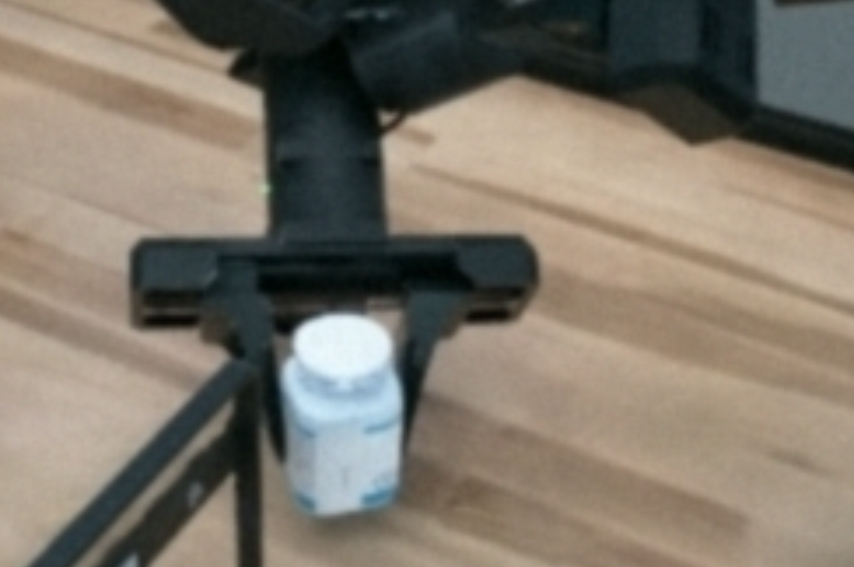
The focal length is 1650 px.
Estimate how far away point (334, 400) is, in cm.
70.2
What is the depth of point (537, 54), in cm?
107.9
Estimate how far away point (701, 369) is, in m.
0.859
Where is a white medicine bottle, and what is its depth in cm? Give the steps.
Pixel: (330, 463)
Edge pixels: (287, 435), (399, 435)
Span in pixels = 399 - 287 = 112 px
Actual span: about 4.8 cm
Depth = focal length * actual span / span in pixels = 1650 * 4.8 / 112 = 70.7 cm
